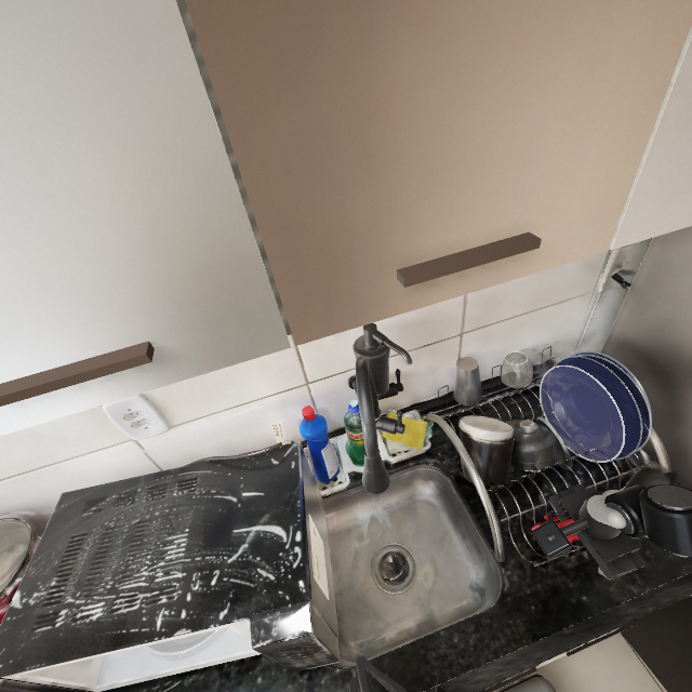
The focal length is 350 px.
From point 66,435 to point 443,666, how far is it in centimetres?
83.8

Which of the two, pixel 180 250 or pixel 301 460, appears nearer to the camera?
pixel 180 250

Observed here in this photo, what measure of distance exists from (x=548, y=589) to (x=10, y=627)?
91.0 centimetres

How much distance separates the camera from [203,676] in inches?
26.14

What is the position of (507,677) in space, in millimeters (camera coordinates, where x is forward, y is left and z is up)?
(598, -275, -565)

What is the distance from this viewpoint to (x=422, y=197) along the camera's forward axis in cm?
31.2

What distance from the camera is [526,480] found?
847mm

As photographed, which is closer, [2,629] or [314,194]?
[314,194]

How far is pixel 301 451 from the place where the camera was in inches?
26.75

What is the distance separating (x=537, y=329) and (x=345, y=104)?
87.2 cm

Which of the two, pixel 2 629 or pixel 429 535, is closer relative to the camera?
pixel 2 629

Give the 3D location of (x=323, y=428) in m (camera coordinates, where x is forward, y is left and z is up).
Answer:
(0.791, 0.050, -0.186)

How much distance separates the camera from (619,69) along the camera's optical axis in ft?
0.965

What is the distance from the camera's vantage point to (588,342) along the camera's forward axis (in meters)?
1.057

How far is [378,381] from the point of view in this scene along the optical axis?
734 millimetres

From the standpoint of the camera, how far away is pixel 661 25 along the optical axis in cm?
28.3

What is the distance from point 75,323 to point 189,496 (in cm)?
45.8
